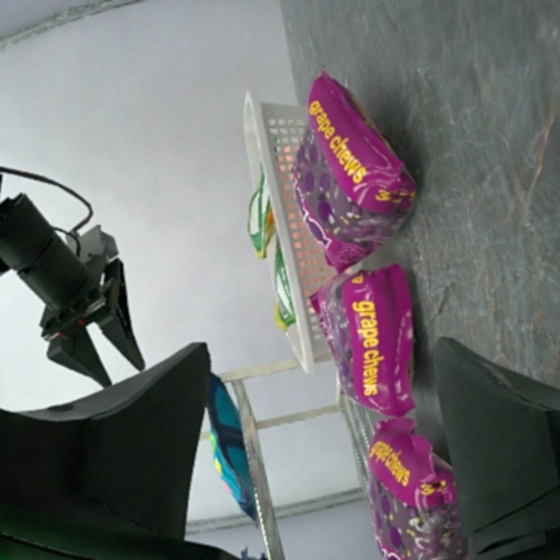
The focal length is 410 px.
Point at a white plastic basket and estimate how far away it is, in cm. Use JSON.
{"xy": [263, 111], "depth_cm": 44.0}
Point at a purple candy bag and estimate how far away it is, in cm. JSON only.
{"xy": [329, 187], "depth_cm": 32.8}
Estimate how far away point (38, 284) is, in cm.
32.3
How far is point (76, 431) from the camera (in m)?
0.067
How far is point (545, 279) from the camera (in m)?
0.184
